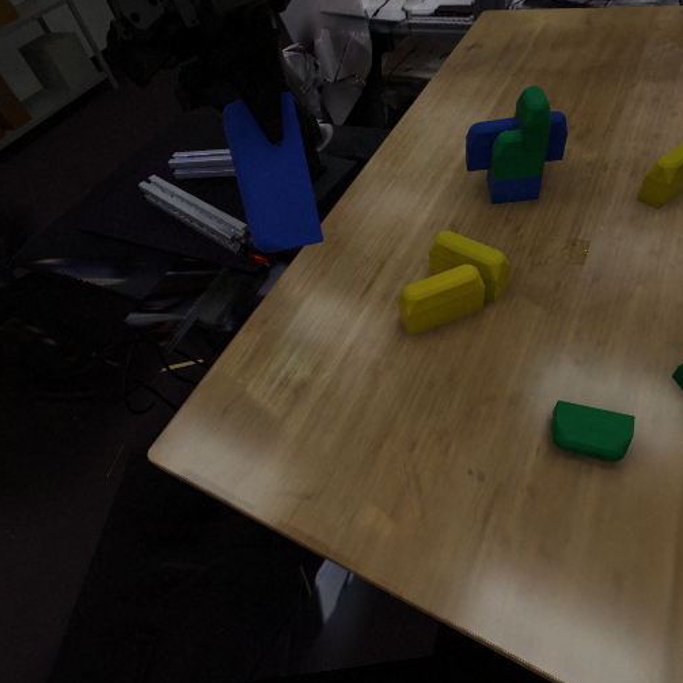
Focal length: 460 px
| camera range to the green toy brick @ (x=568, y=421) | 42.6 cm |
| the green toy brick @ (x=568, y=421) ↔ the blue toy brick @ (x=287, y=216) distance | 31.7 cm |
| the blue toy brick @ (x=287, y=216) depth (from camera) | 40.9 cm |
